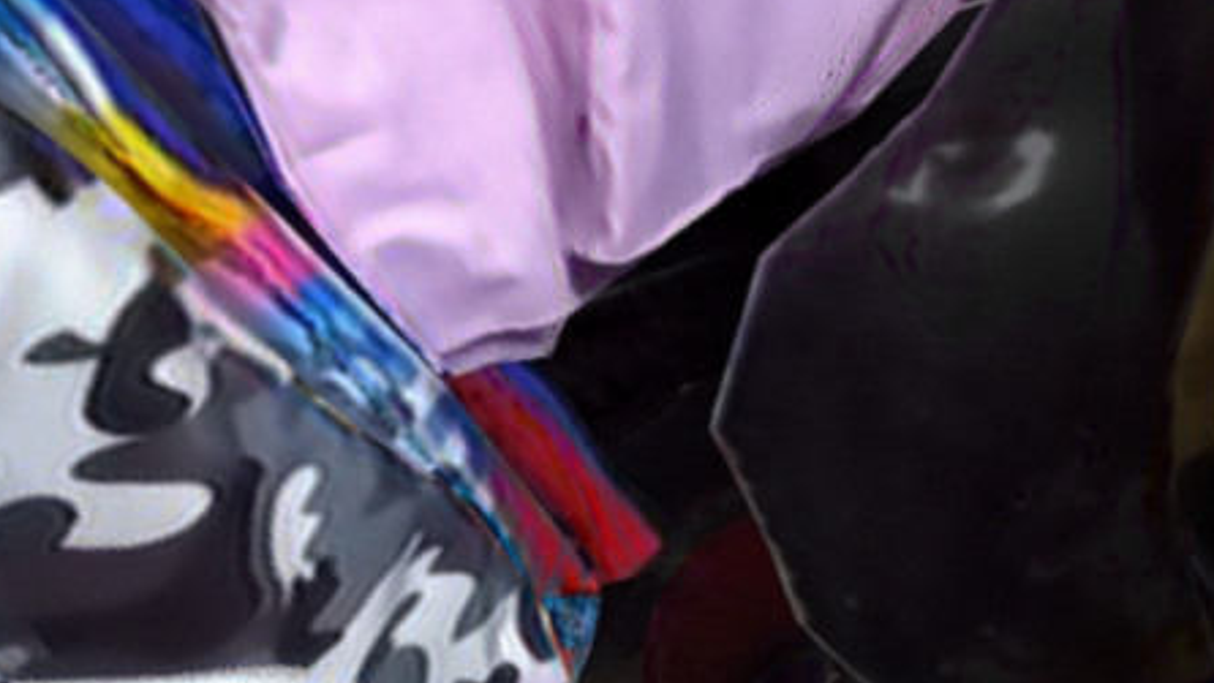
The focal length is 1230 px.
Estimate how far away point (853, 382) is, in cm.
46.6
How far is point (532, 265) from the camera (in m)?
0.539
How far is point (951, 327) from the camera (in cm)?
44.2
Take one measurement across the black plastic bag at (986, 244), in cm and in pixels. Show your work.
Real span ≈ 15.4 cm
Opposite edges: (781, 234), (1210, 255)
Apparent span = √((1210 - 781)² + (255 - 234)²) = 430 px
